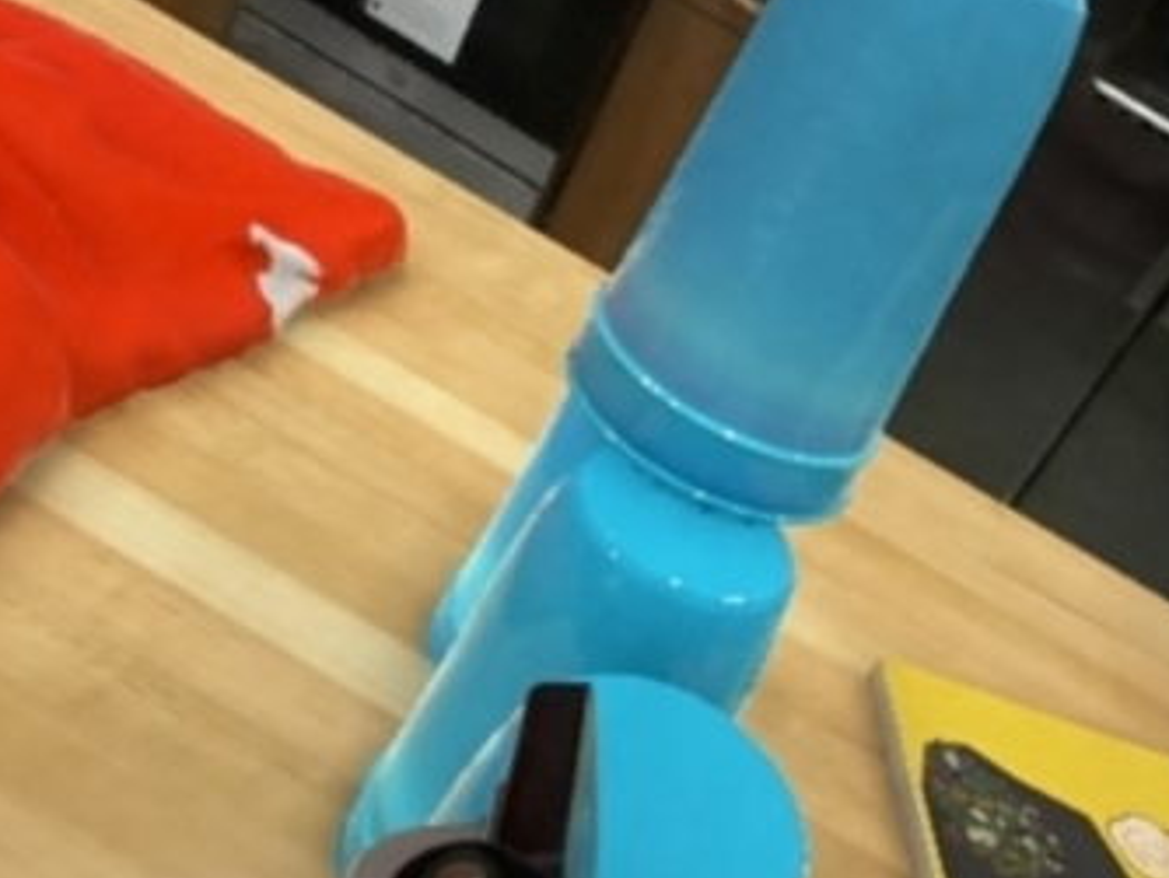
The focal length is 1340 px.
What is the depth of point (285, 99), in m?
0.64
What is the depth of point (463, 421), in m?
0.49
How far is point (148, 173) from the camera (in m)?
0.49
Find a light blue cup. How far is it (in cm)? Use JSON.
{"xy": [848, 64], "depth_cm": 24.3}
